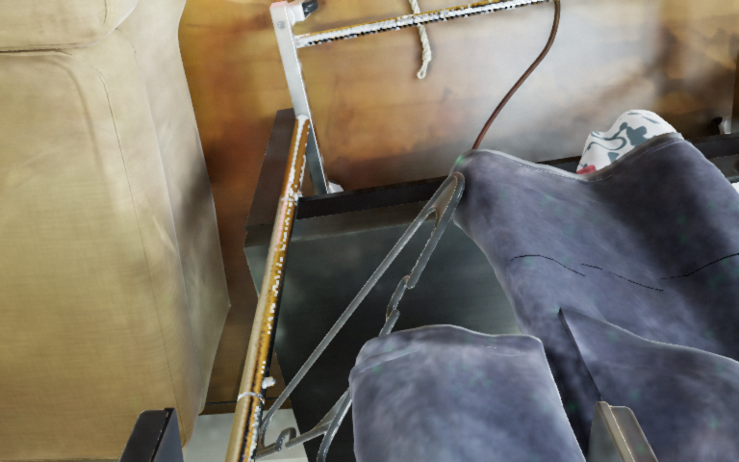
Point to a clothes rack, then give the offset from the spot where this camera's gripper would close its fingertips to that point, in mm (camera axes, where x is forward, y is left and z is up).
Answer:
(293, 64), offset (965, 122, 297)

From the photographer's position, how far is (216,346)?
1357 millimetres

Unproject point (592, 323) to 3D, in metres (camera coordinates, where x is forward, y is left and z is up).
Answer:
(0.421, -0.129, -0.054)

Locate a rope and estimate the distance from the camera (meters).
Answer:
(427, 53), 1.221 meters

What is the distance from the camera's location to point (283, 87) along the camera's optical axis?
1.267m

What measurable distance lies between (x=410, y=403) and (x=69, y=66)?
0.606 metres

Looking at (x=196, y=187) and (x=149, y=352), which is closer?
(x=149, y=352)

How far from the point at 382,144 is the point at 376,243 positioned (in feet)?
1.507

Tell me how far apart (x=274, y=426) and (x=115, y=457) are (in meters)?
0.547

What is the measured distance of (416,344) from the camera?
39.4cm

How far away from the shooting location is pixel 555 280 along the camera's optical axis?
1.518 ft

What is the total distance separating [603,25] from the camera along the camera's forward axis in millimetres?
1213

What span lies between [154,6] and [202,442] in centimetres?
98.0

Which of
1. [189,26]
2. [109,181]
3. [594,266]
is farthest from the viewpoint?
[189,26]

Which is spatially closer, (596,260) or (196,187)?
(596,260)

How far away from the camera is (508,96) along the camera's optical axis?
1.272m

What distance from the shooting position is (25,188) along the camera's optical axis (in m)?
0.846

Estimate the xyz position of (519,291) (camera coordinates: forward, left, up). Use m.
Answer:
(0.463, -0.095, -0.038)

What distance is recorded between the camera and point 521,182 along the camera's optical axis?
0.599 metres
